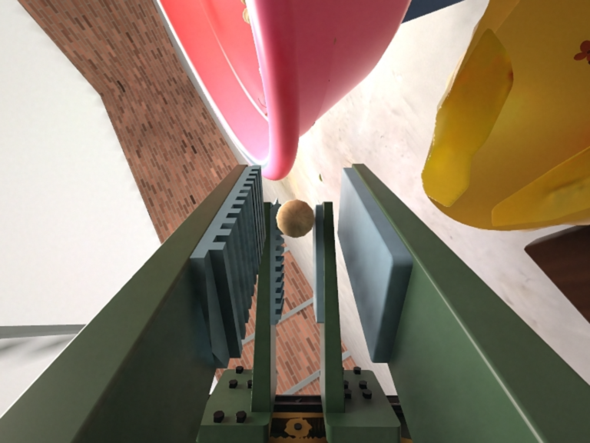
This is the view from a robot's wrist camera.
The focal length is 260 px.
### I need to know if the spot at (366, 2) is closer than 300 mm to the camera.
yes

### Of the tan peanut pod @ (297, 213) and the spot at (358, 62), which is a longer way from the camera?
the spot at (358, 62)

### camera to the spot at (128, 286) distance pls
31 mm

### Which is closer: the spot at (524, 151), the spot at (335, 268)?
the spot at (335, 268)

